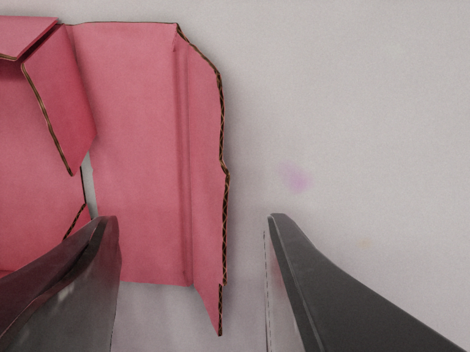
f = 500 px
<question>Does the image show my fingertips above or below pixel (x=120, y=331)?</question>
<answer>above</answer>
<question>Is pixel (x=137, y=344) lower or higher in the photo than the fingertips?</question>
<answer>lower</answer>
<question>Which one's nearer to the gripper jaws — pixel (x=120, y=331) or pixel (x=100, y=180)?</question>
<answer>pixel (x=100, y=180)</answer>
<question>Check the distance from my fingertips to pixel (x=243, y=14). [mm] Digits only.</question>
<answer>61</answer>
